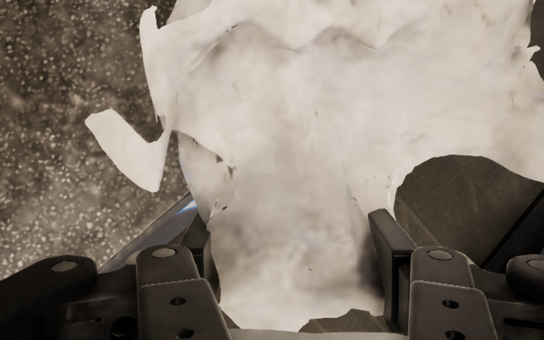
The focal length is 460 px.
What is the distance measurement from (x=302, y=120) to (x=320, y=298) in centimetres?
5.0

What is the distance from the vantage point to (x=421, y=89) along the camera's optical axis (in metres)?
0.14

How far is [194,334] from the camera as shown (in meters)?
0.06

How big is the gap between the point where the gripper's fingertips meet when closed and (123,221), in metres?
0.11

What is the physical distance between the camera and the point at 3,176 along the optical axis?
22.1 centimetres

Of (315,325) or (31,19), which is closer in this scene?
(31,19)

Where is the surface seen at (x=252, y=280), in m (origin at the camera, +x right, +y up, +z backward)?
(-0.005, -0.027, -0.114)

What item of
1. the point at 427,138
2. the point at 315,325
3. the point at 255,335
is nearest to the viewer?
the point at 255,335

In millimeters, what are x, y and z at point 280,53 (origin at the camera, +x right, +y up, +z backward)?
(3, 34, -135)

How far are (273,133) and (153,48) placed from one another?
0.129 feet

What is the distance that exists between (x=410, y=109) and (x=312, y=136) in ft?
0.12

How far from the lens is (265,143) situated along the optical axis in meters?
0.13

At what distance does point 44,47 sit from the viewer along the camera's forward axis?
0.734 ft

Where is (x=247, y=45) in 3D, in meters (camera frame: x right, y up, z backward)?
(-0.007, 0.037, -0.138)

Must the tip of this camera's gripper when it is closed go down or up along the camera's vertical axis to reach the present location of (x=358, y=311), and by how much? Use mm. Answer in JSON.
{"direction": "down", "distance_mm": 308}

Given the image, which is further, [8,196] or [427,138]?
[8,196]

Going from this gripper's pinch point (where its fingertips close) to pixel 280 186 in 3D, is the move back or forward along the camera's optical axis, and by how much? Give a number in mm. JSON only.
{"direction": "back", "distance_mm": 29}

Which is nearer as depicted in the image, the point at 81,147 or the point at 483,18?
the point at 483,18

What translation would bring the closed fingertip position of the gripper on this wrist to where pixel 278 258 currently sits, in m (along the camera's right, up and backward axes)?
(-0.005, 0.000, 0.038)

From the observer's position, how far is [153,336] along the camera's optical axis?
6.1 cm

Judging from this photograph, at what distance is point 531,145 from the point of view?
0.454 feet

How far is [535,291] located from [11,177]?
0.22 meters

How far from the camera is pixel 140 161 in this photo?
10.5 centimetres

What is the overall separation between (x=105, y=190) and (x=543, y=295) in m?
0.19

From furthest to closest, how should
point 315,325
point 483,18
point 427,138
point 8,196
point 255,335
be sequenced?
point 315,325 → point 8,196 → point 427,138 → point 483,18 → point 255,335

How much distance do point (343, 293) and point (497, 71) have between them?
8.1cm

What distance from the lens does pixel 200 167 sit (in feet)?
0.44
